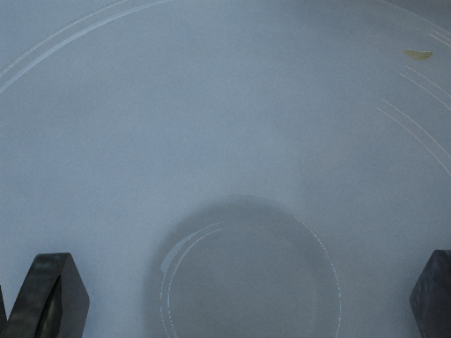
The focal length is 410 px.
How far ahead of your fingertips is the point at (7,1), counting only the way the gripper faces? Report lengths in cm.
Roughly 9.0 cm.
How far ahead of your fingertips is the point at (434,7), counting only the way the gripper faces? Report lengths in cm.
Roughly 8.6 cm.
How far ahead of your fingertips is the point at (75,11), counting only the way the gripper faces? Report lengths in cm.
Roughly 8.6 cm.
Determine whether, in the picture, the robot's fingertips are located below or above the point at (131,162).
The robot's fingertips appear below the point at (131,162) in the picture.
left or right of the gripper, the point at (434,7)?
I'd say right.
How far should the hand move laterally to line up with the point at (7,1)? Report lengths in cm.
8.7 cm to the left.
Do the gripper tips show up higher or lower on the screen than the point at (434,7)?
In the photo, the gripper tips appear lower than the point at (434,7).
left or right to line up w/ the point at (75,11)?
Pretty sure it's left.
